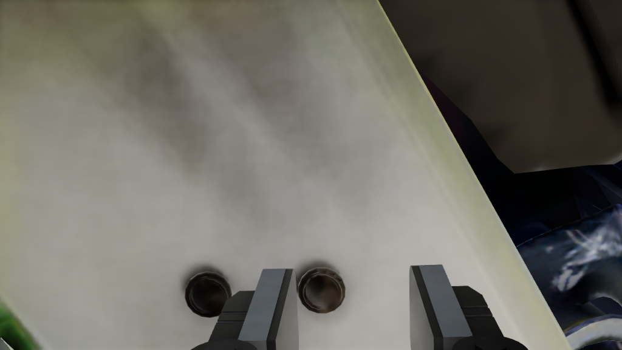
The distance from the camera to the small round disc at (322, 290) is 8 inches.
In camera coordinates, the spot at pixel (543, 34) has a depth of 12 inches.
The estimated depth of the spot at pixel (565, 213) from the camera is 39 inches.
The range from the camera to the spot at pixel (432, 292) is 5 inches.
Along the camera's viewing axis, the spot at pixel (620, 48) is 11 inches out.
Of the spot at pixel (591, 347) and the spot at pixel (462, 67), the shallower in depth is the spot at pixel (462, 67).
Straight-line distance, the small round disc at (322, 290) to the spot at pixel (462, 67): 6 inches.
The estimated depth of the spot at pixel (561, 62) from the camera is 12 inches.
